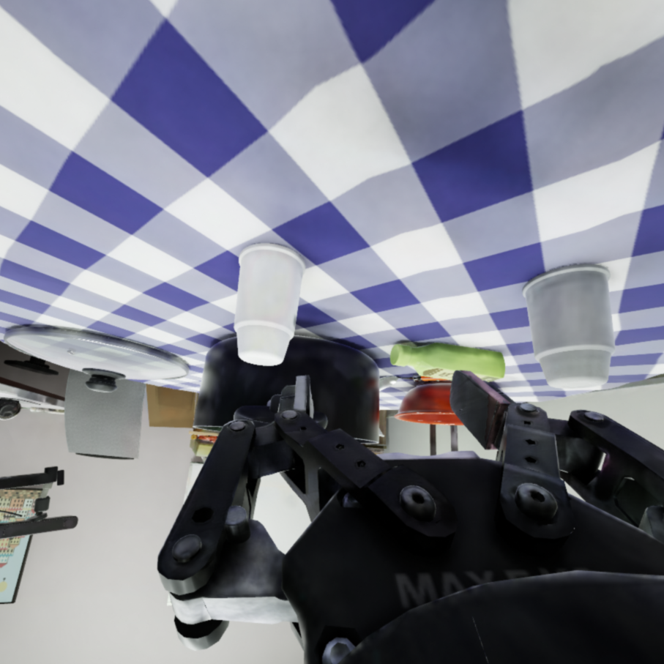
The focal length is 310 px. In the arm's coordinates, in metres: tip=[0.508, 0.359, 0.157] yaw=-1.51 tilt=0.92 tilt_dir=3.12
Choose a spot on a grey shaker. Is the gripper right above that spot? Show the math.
Grey shaker: pixel (573, 361)
Spot straight below the gripper: (380, 246)
Error right in the image ≈ 0.116 m
Error up in the image ≈ -0.014 m
Image right, in the arm's axes = (cos(yaw), sin(yaw)) = (cos(-1.51), sin(-1.51)) = (0.061, -0.998)
Image up, in the arm's axes = (-sin(yaw), cos(yaw)) = (0.998, 0.061)
Move = error right × image right + error up × image up = 0.116 × (0.061, -0.998) + (-0.014) × (0.998, 0.061) = (-0.007, -0.117) m
New position = tip + move = (0.508, 0.359) + (-0.007, -0.117) = (0.501, 0.242) m
Distance to move = √((-0.007)² + (-0.117)²) = 0.117 m
Lined up (within 0.02 m)? 0.117 ≥ 0.02, so no
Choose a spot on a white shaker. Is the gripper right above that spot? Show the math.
White shaker: pixel (277, 279)
Spot straight below the gripper: (380, 246)
Error right in the image ≈ -0.061 m
Error up in the image ≈ -0.006 m
Image right, in the arm's axes = (cos(yaw), sin(yaw)) = (cos(-1.51), sin(-1.51)) = (0.061, -0.998)
Image up, in the arm's axes = (-sin(yaw), cos(yaw)) = (0.998, 0.061)
Move = error right × image right + error up × image up = -0.061 × (0.061, -0.998) + (-0.006) × (0.998, 0.061) = (-0.010, 0.061) m
New position = tip + move = (0.508, 0.359) + (-0.010, 0.061) = (0.498, 0.420) m
Distance to move = √((-0.010)² + 0.061²) = 0.062 m
Lined up (within 0.02 m)? 0.062 ≥ 0.02, so no
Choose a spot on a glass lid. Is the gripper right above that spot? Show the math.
Glass lid: pixel (92, 362)
Spot straight below the gripper: (380, 246)
Error right in the image ≈ -0.356 m
Error up in the image ≈ -0.258 m
Image right, in the arm's axes = (cos(yaw), sin(yaw)) = (cos(-1.51), sin(-1.51)) = (0.061, -0.998)
Image up, in the arm's axes = (-sin(yaw), cos(yaw)) = (0.998, 0.061)
Move = error right × image right + error up × image up = -0.356 × (0.061, -0.998) + (-0.258) × (0.998, 0.061) = (-0.279, 0.340) m
New position = tip + move = (0.508, 0.359) + (-0.279, 0.340) = (0.229, 0.699) m
Distance to move = √((-0.279)² + 0.340²) = 0.440 m
Lined up (within 0.02 m)? 0.440 ≥ 0.02, so no
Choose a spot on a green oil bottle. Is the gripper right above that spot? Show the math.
Green oil bottle: pixel (402, 355)
Spot straight below the gripper: (380, 246)
Error right in the image ≈ 0.054 m
Error up in the image ≈ -0.156 m
Image right, in the arm's axes = (cos(yaw), sin(yaw)) = (cos(-1.51), sin(-1.51)) = (0.061, -0.998)
Image up, in the arm's axes = (-sin(yaw), cos(yaw)) = (0.998, 0.061)
Move = error right × image right + error up × image up = 0.054 × (0.061, -0.998) + (-0.156) × (0.998, 0.061) = (-0.152, -0.063) m
New position = tip + move = (0.508, 0.359) + (-0.152, -0.063) = (0.356, 0.296) m
Distance to move = √((-0.152)² + (-0.063)²) = 0.165 m
Lined up (within 0.02 m)? 0.165 ≥ 0.02, so no
